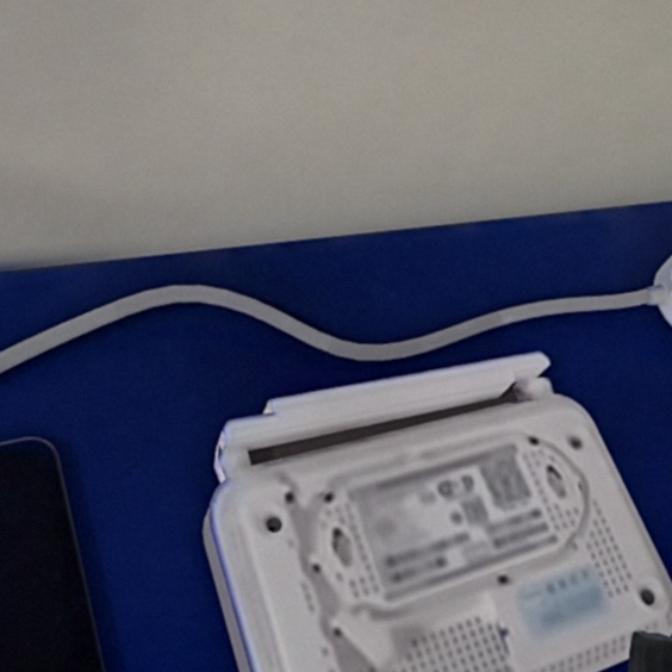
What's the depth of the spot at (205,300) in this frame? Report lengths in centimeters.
The camera is separated from the spot at (205,300) by 36.9 cm.
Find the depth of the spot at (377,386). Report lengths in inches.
The z-distance from the camera to the spot at (377,386) is 13.7 in.
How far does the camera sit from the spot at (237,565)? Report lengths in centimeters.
The range from the camera to the spot at (237,565) is 29.9 cm.
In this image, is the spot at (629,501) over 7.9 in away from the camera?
Yes
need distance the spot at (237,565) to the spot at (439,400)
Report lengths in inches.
As the crow flies, the spot at (237,565) to the spot at (439,400) is 4.6 in.
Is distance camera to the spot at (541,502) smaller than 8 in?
No
